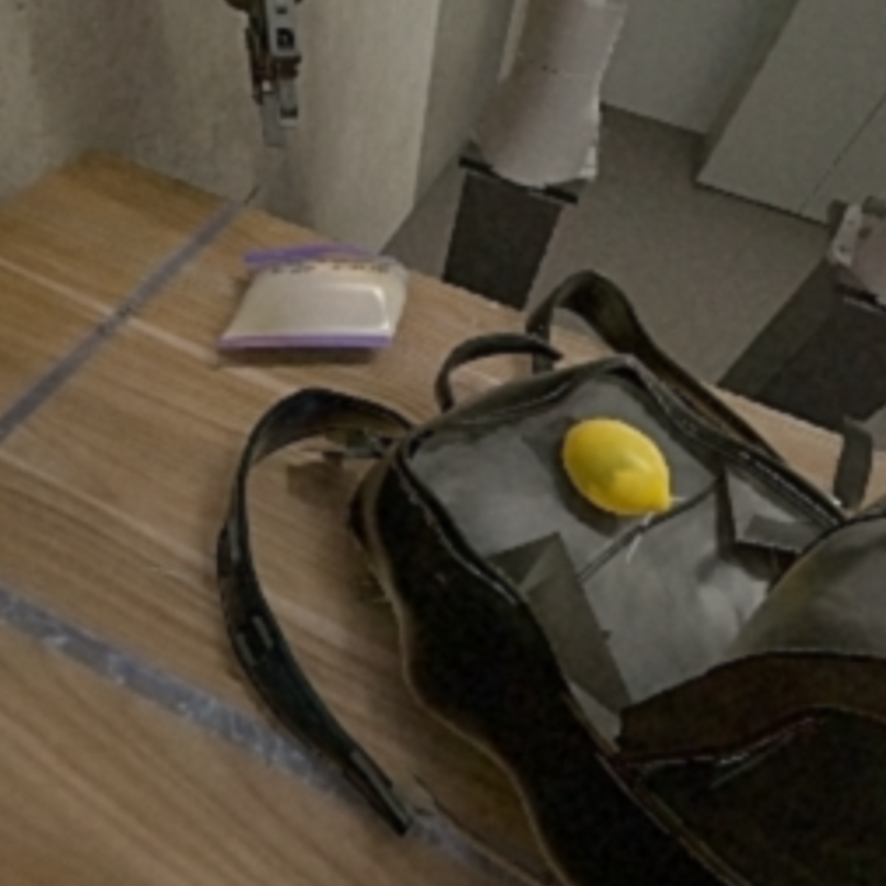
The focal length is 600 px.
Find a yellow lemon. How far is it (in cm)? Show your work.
Position in the image: (628, 478)
Edges: (618, 421), (618, 513)
Apparent size = 513 − 421 = 92 px
True size ≈ 6.3 cm
Distance from the camera = focal length × true size / apparent size = 600 × 6.3 / 92 = 41.1 cm
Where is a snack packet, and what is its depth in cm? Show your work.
Position in the image: (327, 288)
Edges: (246, 295), (406, 295)
Apparent size = 406 − 246 = 160 px
True size ≈ 15.4 cm
Distance from the camera = focal length × true size / apparent size = 600 × 15.4 / 160 = 57.8 cm
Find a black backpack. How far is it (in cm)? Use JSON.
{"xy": [866, 831], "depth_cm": 23.3}
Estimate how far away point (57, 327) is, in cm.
58.5
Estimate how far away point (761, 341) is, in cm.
95.0
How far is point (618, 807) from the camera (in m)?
0.275
